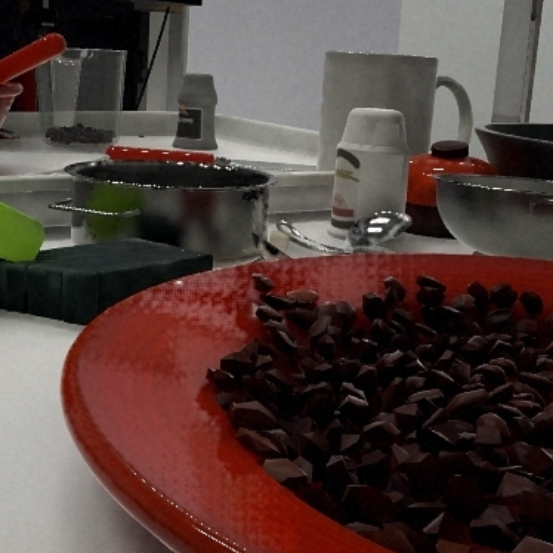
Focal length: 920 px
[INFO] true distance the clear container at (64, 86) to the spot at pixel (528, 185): 421 millimetres
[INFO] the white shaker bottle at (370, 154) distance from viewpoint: 479 millimetres
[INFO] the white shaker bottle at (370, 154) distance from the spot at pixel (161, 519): 362 millimetres
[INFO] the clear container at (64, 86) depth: 745 millimetres
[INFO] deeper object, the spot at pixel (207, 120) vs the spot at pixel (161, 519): the spot at pixel (207, 120)
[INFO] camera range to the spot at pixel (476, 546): 181 millimetres
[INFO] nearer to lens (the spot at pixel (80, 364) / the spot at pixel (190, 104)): the spot at pixel (80, 364)
